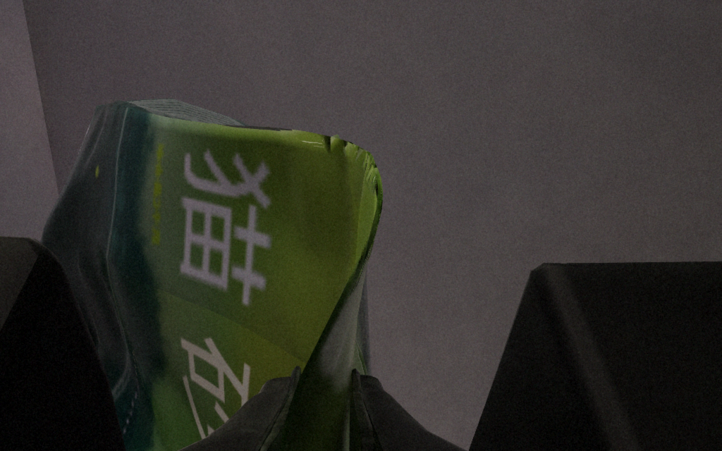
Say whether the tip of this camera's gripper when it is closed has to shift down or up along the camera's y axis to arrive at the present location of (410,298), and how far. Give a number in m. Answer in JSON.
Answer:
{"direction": "down", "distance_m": 0.028}

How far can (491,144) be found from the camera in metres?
0.504

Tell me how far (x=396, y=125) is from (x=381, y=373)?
17.6cm

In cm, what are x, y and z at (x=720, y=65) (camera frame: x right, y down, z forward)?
(17.9, -8.0, 41.9)

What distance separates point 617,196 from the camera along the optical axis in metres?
0.465

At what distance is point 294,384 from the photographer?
0.125 metres

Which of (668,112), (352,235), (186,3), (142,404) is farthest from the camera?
(186,3)

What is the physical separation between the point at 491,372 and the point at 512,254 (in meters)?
0.082

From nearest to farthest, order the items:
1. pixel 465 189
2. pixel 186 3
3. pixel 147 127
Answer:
pixel 147 127, pixel 465 189, pixel 186 3

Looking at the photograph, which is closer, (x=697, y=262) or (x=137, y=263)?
(x=697, y=262)

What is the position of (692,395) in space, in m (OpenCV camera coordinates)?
(0.009, 0.004, 0.022)

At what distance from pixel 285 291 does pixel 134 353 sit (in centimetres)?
8.9

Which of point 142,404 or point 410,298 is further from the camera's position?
point 410,298

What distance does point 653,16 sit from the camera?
43.2 cm

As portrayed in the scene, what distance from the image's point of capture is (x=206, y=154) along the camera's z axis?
198 mm

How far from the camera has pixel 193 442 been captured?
0.726 feet

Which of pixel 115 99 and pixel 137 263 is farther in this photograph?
pixel 115 99

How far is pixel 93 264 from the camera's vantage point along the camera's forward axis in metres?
0.269

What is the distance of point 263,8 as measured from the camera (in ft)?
1.922

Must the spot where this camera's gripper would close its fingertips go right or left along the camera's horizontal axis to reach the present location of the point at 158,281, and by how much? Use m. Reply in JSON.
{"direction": "left", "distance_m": 0.049}

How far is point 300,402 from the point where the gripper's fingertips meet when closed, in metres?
0.050

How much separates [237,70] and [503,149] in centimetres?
21.9

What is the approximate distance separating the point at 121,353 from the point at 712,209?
0.313 meters

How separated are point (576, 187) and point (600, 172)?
17 mm

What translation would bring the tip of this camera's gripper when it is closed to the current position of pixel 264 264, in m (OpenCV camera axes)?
(-0.018, -0.012, 0.056)

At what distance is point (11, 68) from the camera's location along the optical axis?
2.414 feet

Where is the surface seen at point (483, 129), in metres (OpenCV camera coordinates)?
(0.073, -0.058, 0.504)
